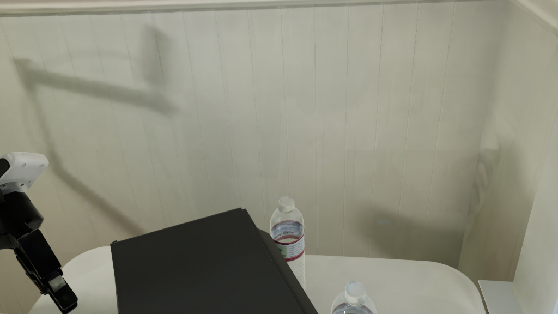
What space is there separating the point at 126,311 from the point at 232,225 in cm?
19.3

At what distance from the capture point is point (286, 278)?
601 mm

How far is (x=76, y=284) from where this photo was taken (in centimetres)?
89.6

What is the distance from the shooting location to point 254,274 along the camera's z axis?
604 mm

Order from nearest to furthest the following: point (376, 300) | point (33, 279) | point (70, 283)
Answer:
point (33, 279), point (376, 300), point (70, 283)

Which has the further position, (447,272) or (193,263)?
(447,272)

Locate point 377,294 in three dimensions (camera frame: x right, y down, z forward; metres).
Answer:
(0.175, 0.243, 0.832)

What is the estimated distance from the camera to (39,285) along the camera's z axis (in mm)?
635

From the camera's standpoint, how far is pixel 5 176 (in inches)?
24.47

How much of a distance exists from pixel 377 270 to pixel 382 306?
0.292ft

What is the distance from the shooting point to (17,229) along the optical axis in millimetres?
618

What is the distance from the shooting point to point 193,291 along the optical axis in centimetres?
58.4

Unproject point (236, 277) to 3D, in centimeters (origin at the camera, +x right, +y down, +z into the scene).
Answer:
(-5.4, 15.4, 60.2)

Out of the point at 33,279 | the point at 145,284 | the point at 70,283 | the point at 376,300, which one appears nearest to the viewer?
the point at 145,284

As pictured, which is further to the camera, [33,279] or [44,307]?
[44,307]

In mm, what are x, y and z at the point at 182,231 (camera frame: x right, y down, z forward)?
(-141, 110, 688)

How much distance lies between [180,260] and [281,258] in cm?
14.3

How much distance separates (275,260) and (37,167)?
1.172ft

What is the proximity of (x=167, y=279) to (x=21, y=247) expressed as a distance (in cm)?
18.4

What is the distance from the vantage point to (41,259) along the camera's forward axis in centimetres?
59.5

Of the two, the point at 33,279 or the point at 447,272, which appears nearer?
the point at 33,279

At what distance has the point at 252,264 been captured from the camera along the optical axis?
2.038 ft

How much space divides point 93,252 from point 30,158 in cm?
38.9
